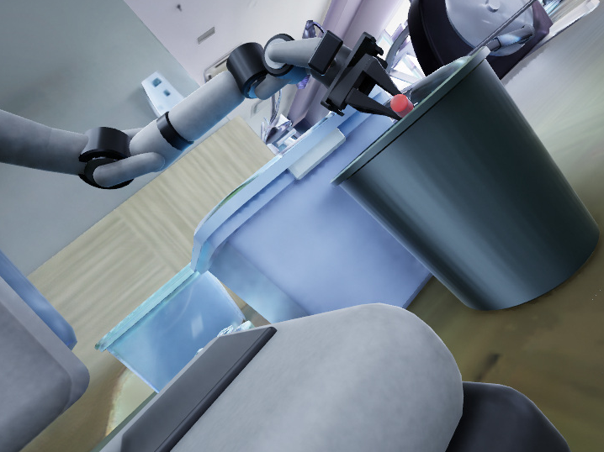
distance camera the light blue storage box lid at (236, 197)
Use cm.

49.2cm

Find the distance between the spot at pixel (475, 20) and the camera. Use cm.

190.9cm

How far is the spot at pixel (151, 380) from where the picture was taken? Use cm.

157.1cm

Is it the spot at pixel (418, 266) or the spot at pixel (490, 232) that's closer to the camera?

the spot at pixel (490, 232)

How much distance separates the camera from the spot at pixel (485, 118)? Use cm.

37.0cm

